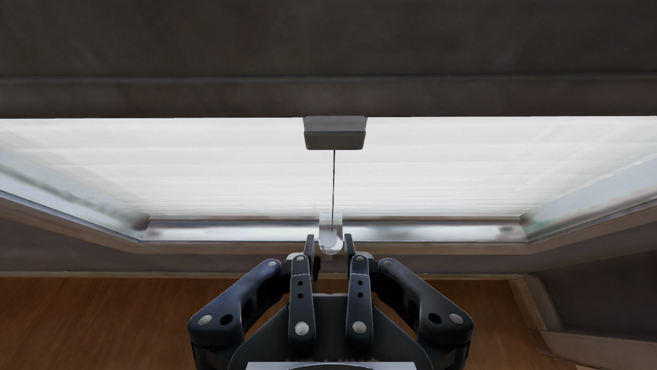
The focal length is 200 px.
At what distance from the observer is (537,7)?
83 millimetres

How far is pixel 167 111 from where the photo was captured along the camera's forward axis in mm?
124

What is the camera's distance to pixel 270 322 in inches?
3.80

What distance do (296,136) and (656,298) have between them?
0.823 metres

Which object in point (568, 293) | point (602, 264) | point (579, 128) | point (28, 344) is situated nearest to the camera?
point (579, 128)

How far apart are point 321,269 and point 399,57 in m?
0.666

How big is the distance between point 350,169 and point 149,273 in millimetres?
929

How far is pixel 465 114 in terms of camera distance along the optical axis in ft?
0.406

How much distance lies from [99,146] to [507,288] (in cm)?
115.2

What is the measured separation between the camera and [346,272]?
2.364 feet

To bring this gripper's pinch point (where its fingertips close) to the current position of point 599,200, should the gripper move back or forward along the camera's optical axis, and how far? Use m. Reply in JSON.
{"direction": "forward", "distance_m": 0.065}

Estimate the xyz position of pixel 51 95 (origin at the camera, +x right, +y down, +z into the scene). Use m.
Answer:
(-0.159, -0.051, 0.115)

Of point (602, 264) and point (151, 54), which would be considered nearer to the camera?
point (151, 54)

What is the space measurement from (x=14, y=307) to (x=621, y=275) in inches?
75.16

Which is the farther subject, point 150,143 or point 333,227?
point 333,227

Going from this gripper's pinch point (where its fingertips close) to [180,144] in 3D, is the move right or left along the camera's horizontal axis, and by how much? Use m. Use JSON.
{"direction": "left", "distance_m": 0.143}

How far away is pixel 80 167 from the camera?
0.232m

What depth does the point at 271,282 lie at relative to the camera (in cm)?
13.2

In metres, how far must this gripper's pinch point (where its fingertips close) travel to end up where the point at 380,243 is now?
0.189

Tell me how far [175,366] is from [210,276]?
0.913 feet

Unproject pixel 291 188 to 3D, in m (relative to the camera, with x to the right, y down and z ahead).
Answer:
(-0.051, 0.005, 0.277)

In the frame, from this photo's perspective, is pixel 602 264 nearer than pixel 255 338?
No

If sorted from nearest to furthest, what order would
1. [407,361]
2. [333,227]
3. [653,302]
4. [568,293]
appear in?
[407,361] → [333,227] → [653,302] → [568,293]

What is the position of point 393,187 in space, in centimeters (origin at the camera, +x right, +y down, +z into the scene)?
(8.8, 0.3, 27.1)

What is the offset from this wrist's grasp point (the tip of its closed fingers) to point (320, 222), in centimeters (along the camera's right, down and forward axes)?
(-1.4, 0.7, 14.0)

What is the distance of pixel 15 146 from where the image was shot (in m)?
0.197

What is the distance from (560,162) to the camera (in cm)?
21.4
